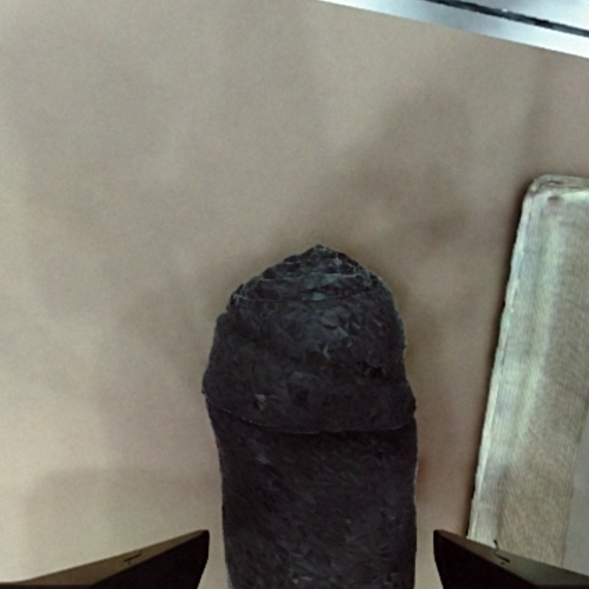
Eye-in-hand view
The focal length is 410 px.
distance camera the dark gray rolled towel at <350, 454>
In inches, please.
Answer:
5.6
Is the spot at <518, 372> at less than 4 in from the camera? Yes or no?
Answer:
No.
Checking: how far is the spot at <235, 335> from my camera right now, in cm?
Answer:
14.3
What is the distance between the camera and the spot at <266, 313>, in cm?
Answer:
13.7
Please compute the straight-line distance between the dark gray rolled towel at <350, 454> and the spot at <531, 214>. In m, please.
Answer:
0.145
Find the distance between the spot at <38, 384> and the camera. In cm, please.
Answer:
19.5
